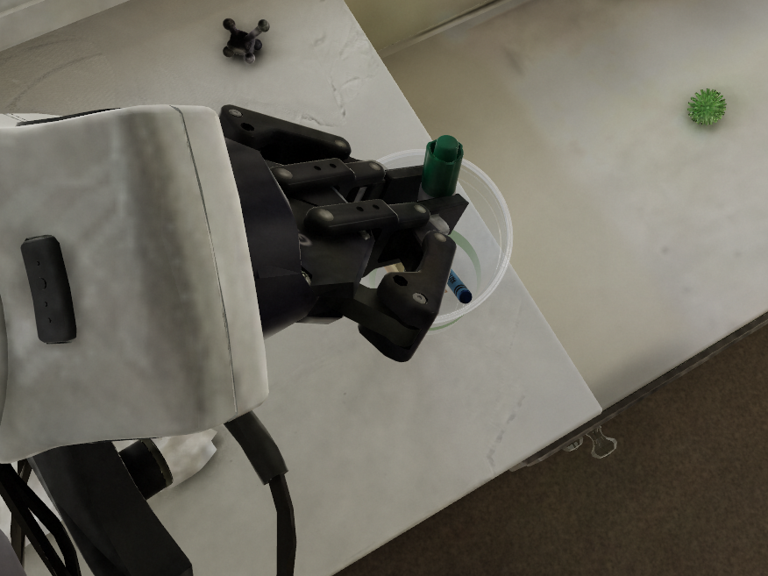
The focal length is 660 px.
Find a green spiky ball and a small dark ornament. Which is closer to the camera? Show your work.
Green spiky ball: at (707, 103), depth ≈ 69.7 cm
Small dark ornament: at (242, 41), depth ≈ 49.1 cm
Depths: 49.1 < 69.7
Closer to the camera: small dark ornament
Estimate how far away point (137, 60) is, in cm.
50.2
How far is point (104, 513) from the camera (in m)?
0.195
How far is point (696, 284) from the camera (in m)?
0.660
